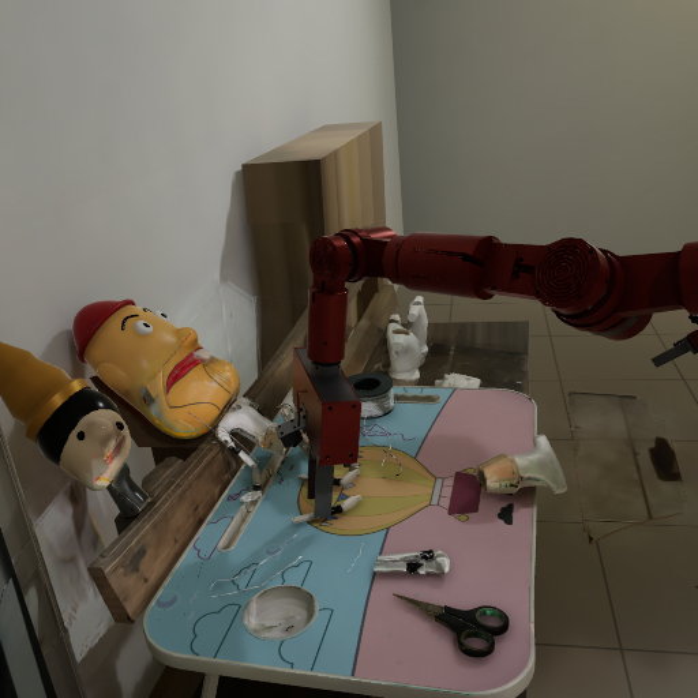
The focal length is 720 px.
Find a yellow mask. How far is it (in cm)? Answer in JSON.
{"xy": [173, 370], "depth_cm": 101.0}
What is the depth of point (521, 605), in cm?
72.7
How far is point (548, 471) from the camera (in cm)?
89.5
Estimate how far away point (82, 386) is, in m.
0.836
